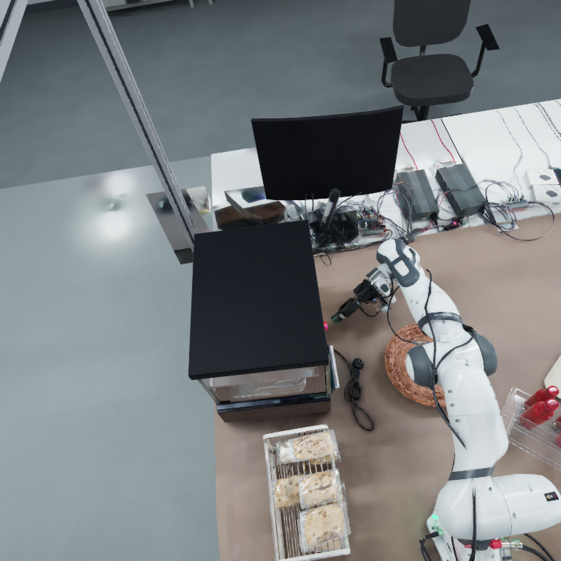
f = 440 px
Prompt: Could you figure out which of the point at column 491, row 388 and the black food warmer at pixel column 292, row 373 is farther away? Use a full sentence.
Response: Of the point at column 491, row 388 and the black food warmer at pixel column 292, row 373, the one sitting further away is the black food warmer at pixel column 292, row 373.

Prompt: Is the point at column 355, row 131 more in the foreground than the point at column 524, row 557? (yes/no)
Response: No.

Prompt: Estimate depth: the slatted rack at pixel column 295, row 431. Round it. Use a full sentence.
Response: From the viewpoint of this photo, the slatted rack at pixel column 295, row 431 is 123cm away.

